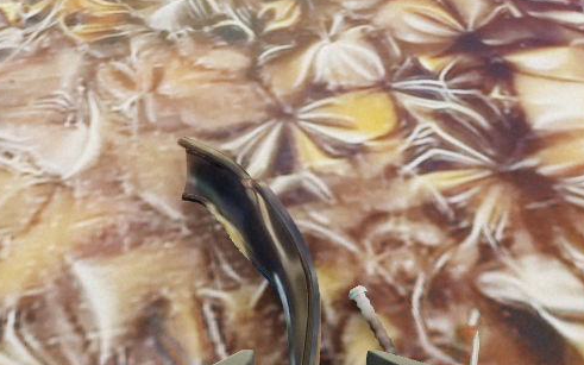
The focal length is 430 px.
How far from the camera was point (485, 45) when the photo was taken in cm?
18.4

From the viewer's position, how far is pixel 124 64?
0.566ft

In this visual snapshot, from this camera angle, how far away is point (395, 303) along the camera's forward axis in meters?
0.127

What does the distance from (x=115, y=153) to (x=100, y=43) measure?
0.060 metres

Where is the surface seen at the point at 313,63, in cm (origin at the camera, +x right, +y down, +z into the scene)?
(0.9, -4.9, 17.6)

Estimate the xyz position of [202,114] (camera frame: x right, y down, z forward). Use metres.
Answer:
(-0.034, -0.026, 0.160)

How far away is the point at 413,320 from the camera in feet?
0.409

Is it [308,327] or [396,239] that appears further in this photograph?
[396,239]

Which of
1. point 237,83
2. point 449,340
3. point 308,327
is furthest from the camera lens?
point 237,83

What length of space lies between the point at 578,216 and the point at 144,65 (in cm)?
16.7

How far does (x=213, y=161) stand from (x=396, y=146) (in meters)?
0.066

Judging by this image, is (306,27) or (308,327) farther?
(306,27)

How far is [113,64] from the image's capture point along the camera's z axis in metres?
0.172

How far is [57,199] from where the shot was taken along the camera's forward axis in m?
0.140

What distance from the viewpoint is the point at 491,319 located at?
126mm

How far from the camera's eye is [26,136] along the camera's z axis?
0.153m

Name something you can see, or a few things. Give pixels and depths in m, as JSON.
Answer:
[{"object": "small screw", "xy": [365, 310], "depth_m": 0.122}]

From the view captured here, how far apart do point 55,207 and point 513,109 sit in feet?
0.554
